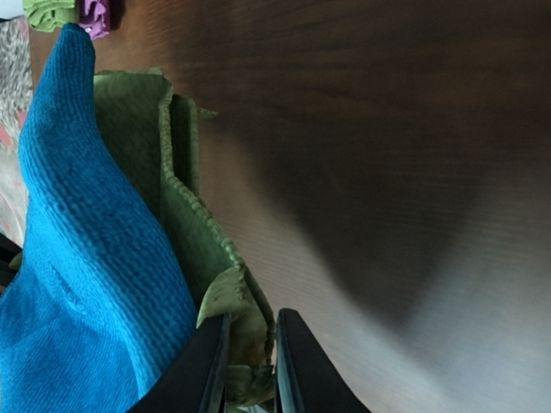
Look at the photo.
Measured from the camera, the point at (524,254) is 18.8 centimeters away.
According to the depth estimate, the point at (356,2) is 24.0 centimeters from the camera.
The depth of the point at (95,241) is 10.3 centimeters.
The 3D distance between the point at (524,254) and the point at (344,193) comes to 10.3 centimeters.
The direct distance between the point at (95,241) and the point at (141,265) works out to 1.4 centimeters.
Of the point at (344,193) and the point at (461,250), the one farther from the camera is the point at (344,193).
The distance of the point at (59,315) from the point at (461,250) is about 19.1 centimeters.
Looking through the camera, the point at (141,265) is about 10.2 centimeters away.
